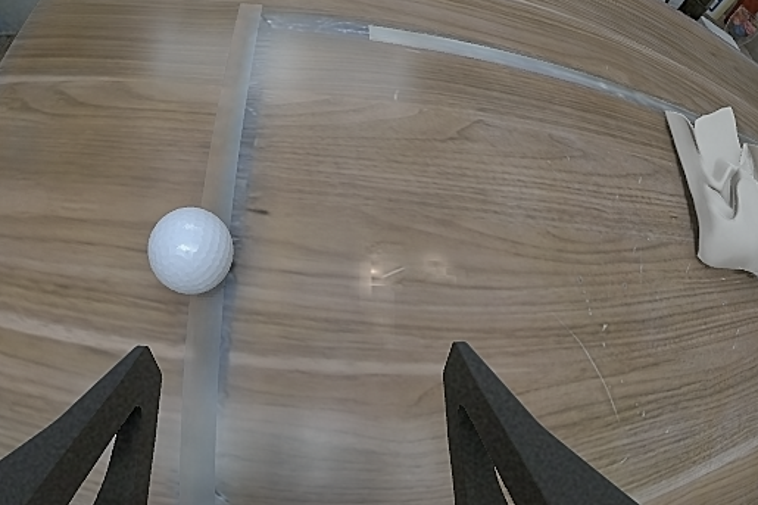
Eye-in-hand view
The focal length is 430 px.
How far should I advance the hand so its fingertips are level with the small white ball at x=195, y=234?
A. 85 millimeters
B. 174 millimeters
C. 733 millimeters
D. 357 millimeters
A

Work out how far the gripper fingertips are from the beige cloth at x=751, y=196.
A. 838 millimeters
B. 429 millimeters
B

Do you know how far the fingertips are from the spot at pixel x=390, y=106?
A. 130 millimeters
B. 218 millimeters
B

Side offset from my fingertips to the small white ball at x=195, y=234?
A. right: 52 millimeters
B. left: 52 millimeters
B

Along the approach direction, how far must the gripper still advance to reach the spot at pixel x=533, y=0?
A. 1809 millimeters
B. 825 millimeters
C. 376 millimeters
D. 172 millimeters
C

I'm aiming for the spot at pixel x=533, y=0: left or right from here?
A. right
B. left
A

On which side, left or right, of the fingers is the spot at pixel x=196, y=374?
A. left
B. right
A

